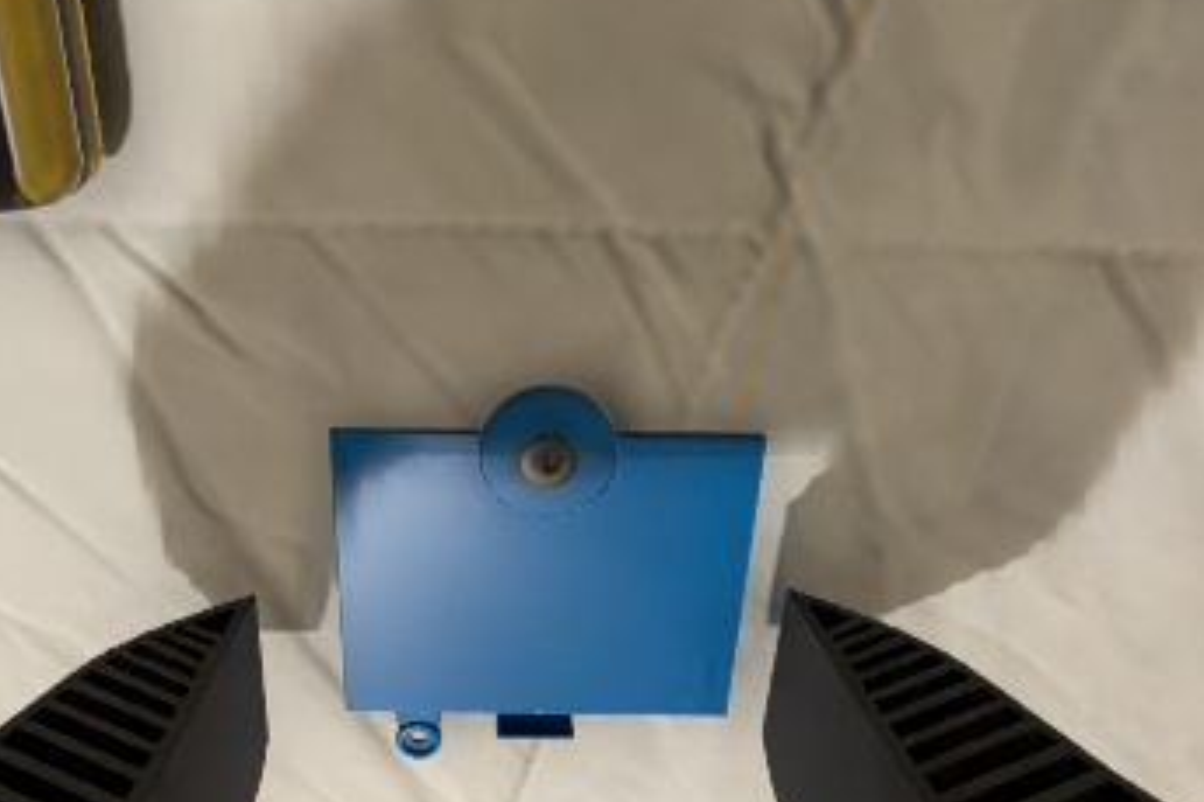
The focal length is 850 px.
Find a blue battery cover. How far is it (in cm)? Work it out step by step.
Pixel: (589, 614)
Opposite edges: (336, 581), (748, 556)
Size in the image = √((748 - 336)² + (581 - 556)²) = 413 px
Real size ≈ 5.6 cm
Distance from the camera = focal length · real size / size in the image = 850 · 5.6 / 413 = 11.5 cm
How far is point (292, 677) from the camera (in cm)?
13.3
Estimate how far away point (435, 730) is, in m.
0.127
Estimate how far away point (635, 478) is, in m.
0.111
